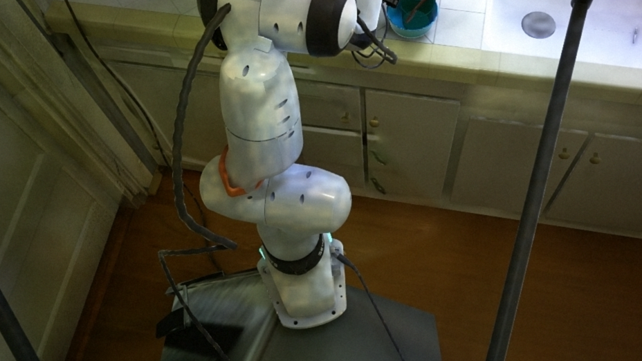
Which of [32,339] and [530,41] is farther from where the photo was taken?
[32,339]

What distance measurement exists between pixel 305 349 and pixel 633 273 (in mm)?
1296

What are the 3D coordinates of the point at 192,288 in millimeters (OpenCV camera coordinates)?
(-286, 240, 1415)

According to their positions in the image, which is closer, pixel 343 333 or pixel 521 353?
pixel 343 333

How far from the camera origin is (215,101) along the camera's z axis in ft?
6.044

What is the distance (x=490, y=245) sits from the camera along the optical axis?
2140mm

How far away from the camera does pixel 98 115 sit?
191.2 cm

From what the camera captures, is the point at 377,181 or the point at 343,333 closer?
the point at 343,333

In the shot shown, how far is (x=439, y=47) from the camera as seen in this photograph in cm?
144.9

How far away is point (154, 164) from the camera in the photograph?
2.353 m

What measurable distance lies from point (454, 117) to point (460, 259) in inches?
25.73

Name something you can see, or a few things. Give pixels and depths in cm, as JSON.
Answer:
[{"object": "power cord", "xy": [78, 25], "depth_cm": 155.9}]

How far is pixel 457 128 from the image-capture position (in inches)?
67.52

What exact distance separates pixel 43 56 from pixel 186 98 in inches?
39.62

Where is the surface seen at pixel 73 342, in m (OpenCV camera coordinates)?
(-0.821, 0.539, 2.111)

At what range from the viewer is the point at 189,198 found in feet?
7.561

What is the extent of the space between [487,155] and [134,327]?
4.184 ft

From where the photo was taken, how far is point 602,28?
5.376ft
